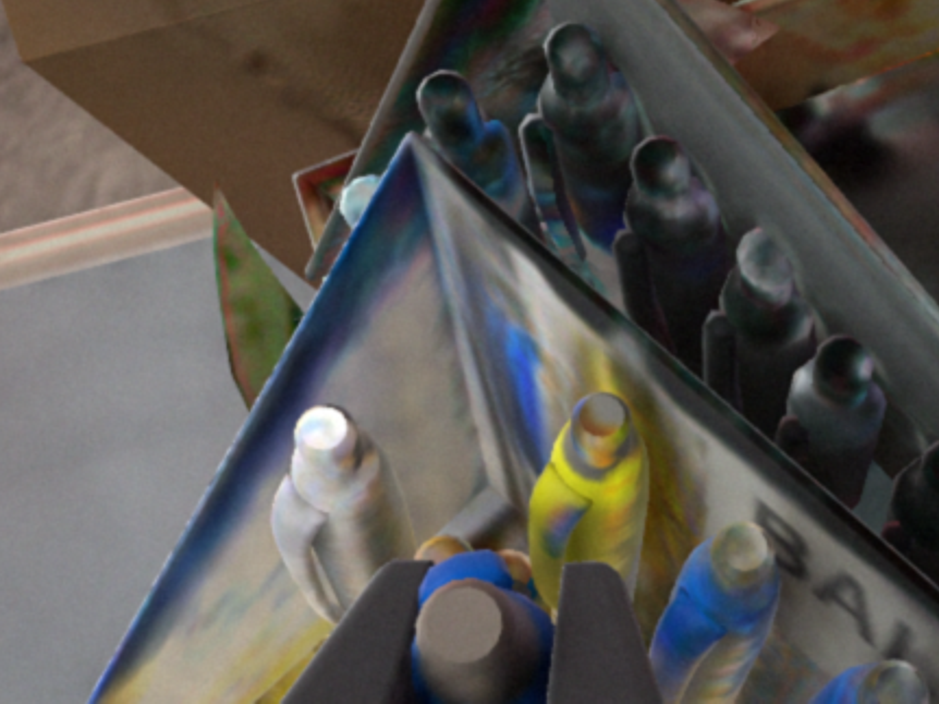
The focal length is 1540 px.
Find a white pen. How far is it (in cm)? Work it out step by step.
Position in the image: (351, 515)
Opposite edges: (278, 546), (394, 469)
Span in pixels = √((394 - 278)² + (546 - 469)²) = 139 px
Actual span ≈ 1.3 cm
Distance = focal length × actual span / span in pixels = 1540 × 1.3 / 139 = 14.4 cm
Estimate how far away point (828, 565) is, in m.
0.132
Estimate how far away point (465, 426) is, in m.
0.201
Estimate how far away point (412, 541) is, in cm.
15.7
